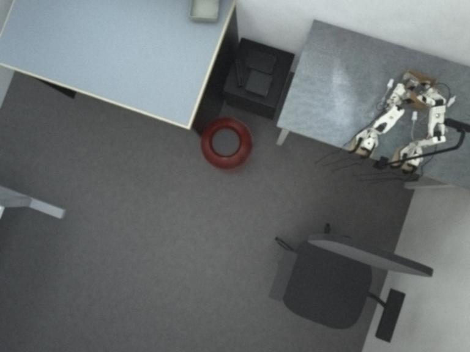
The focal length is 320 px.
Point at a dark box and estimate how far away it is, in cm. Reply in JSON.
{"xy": [265, 80], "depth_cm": 205.6}
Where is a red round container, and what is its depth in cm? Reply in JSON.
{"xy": [222, 142], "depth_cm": 193.1}
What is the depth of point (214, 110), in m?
2.221
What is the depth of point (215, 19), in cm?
169.4
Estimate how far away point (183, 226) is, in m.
2.411
